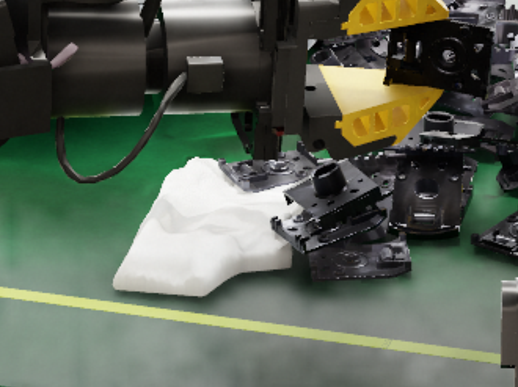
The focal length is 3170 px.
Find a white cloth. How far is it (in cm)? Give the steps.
Position in the image: (225, 235)
Edge pixels: (144, 219), (291, 253)
Apparent size = sqrt((291 - 144)^2 + (253 - 219)^2) = 151 px
Real size ≈ 8.3 cm
Depth = focal length * real size / apparent size = 3170 * 8.3 / 151 = 174.2 cm
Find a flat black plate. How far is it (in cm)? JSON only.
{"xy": [350, 231], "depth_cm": 166.0}
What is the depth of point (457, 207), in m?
1.70
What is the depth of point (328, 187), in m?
1.67
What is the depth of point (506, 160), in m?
1.75
